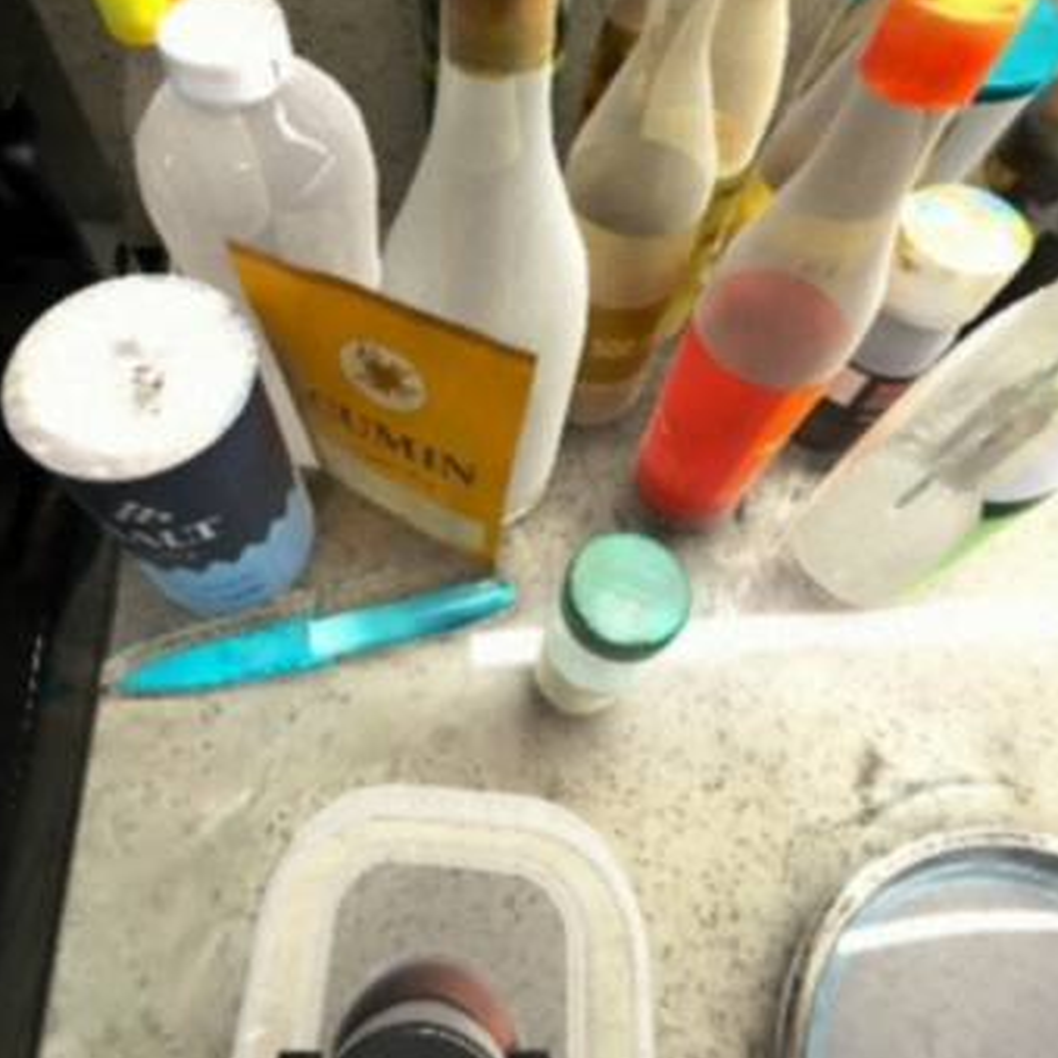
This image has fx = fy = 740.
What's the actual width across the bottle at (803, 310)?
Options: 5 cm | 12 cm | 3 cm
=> 5 cm
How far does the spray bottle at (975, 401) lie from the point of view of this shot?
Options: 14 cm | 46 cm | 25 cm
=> 25 cm
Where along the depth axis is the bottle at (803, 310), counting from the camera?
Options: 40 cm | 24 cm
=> 24 cm
